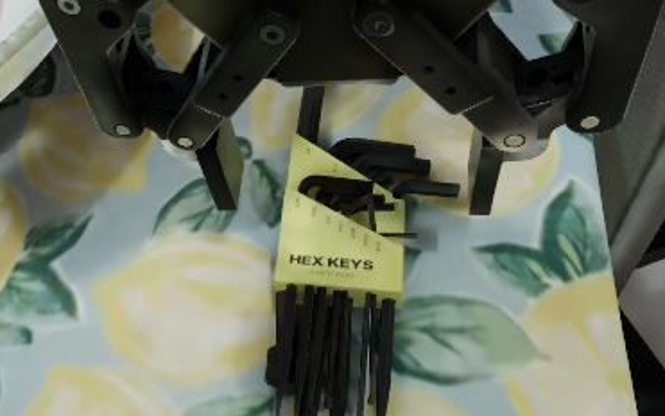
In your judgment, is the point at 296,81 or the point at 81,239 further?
the point at 81,239

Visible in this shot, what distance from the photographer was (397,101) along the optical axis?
33.4cm

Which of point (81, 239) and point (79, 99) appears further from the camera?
point (79, 99)

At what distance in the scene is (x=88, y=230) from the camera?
30.1cm

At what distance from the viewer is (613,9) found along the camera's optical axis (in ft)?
0.525

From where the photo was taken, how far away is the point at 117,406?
254 millimetres

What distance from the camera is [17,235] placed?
0.302m

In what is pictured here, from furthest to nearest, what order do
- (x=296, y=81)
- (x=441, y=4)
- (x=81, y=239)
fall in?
(x=81, y=239) → (x=296, y=81) → (x=441, y=4)

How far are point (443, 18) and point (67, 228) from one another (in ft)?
0.677

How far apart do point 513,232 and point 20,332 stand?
0.687 feet

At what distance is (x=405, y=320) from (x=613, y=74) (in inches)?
4.96

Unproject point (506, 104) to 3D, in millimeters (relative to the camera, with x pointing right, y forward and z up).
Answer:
(44, 188, 26)

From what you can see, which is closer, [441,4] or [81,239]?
[441,4]

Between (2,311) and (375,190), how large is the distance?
0.553 feet

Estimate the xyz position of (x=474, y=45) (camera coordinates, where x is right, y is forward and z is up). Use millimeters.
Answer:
(35, 185, 41)

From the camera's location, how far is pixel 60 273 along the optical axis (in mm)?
289

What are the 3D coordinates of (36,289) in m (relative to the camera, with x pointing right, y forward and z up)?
(-0.130, 0.285, -0.036)

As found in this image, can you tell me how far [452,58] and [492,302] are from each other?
0.129 metres

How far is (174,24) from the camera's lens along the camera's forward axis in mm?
376

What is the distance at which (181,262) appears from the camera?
289 mm

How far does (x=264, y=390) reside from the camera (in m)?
0.256

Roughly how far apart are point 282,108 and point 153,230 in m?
0.088

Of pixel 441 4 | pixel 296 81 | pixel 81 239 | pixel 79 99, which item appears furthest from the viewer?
pixel 79 99
